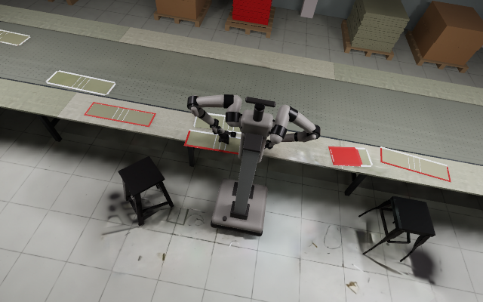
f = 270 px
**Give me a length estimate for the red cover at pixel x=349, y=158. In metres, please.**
0.33

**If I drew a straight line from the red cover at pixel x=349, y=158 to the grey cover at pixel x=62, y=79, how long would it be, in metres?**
2.62

